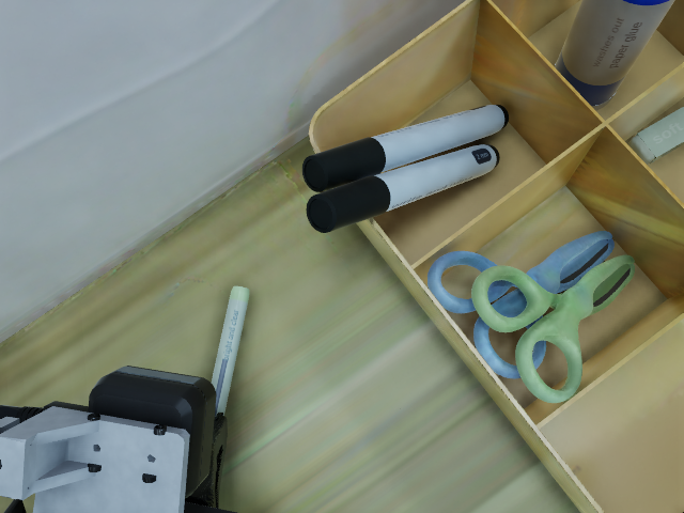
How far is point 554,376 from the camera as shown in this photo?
335 mm

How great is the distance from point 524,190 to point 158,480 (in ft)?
0.624

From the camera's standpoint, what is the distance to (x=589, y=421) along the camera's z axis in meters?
0.328

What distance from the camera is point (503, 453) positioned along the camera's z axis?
33.1 cm

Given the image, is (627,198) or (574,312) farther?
(627,198)

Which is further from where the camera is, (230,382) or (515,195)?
(230,382)

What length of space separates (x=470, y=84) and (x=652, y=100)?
0.346 feet

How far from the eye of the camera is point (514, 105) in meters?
0.348

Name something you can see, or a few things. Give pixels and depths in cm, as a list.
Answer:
- black white marker (479,156): 33.7 cm
- green highlighter pen (237,307): 35.2 cm
- green scissors (612,273): 32.3 cm

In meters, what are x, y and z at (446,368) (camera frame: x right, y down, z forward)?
(0.055, 0.059, 0.344)

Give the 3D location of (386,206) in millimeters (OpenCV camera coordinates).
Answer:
(19, -21, 274)

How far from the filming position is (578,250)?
12.72 inches

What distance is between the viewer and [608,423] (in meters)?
0.327

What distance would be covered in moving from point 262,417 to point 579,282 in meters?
0.177

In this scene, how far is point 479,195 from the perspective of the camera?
0.362 meters

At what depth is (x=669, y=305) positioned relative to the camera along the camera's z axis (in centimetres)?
31.1

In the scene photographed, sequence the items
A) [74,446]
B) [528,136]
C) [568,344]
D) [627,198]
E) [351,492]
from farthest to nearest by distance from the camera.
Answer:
[528,136]
[351,492]
[627,198]
[568,344]
[74,446]

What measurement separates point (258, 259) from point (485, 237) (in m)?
0.127
